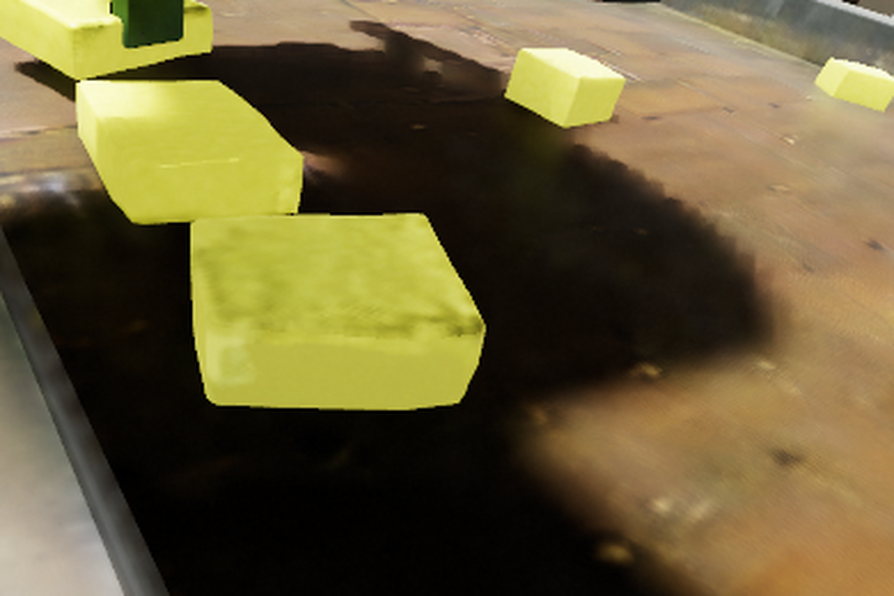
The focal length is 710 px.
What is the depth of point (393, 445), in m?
0.13
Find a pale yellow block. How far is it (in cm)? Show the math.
Pixel: (539, 74)
Opposite edges: (513, 67), (614, 107)
Size in the image = sqrt((614 - 513)**2 + (107 - 67)**2) = 109 px
Physical size ~ 4.7 cm
Depth = focal length * physical size / size in the image = 710 * 4.7 / 109 = 30.6 cm
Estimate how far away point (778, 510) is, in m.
0.13
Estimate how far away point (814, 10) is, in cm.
52.1
